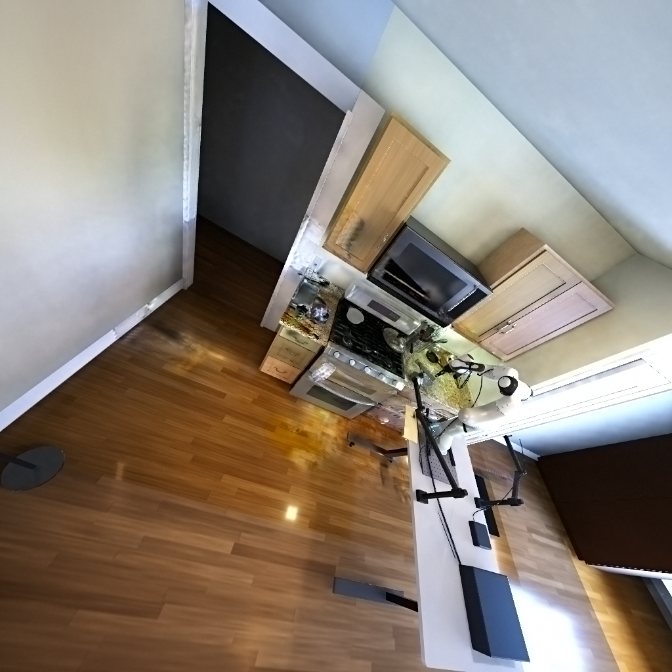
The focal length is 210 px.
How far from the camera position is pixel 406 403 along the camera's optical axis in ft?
6.932

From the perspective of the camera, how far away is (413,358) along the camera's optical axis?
2.143 metres

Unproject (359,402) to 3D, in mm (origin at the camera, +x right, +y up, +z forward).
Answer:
(221, -613, 1974)

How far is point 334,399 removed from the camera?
213.9cm

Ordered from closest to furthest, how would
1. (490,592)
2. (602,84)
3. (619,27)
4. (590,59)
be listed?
(619,27) → (590,59) → (602,84) → (490,592)

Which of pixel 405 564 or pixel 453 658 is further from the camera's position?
pixel 405 564

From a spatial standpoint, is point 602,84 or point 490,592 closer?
point 602,84

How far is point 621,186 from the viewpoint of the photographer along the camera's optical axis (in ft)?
3.035

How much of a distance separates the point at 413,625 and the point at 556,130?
126.90 inches

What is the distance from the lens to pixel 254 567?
1429mm

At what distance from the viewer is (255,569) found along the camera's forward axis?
1427mm

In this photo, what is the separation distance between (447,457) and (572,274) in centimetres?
148.0

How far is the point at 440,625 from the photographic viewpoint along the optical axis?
100.6cm

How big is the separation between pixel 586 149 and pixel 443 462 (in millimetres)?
1578

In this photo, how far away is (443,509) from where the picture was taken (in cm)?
136.5

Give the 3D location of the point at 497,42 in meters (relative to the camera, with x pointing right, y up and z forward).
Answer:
(0.544, 0.988, 0.721)

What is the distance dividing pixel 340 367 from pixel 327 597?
1.616 meters
